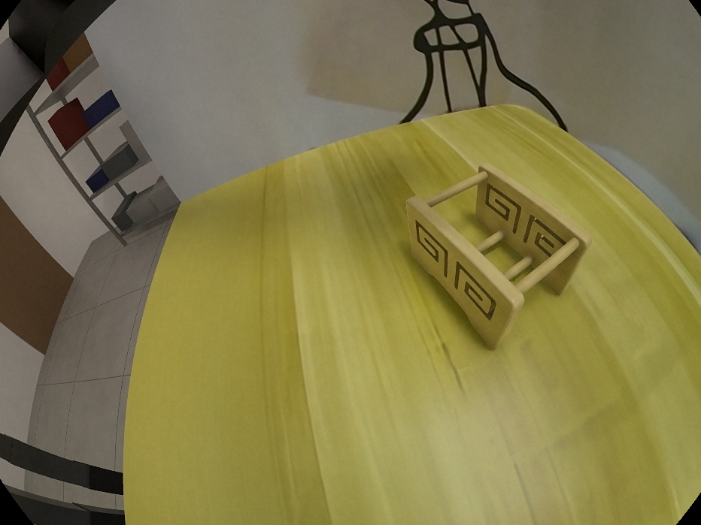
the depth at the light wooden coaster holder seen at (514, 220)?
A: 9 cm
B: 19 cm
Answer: B
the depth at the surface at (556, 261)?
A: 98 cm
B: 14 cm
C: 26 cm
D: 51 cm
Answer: B
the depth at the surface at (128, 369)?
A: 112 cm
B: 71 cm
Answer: A
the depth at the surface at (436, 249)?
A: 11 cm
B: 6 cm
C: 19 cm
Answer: C
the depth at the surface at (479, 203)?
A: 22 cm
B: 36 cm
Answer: A
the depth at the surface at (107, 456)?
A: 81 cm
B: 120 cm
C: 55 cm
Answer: A
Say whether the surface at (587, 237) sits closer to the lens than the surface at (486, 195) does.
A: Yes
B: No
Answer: A
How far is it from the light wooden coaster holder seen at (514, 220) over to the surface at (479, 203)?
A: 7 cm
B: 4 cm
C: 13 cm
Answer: B
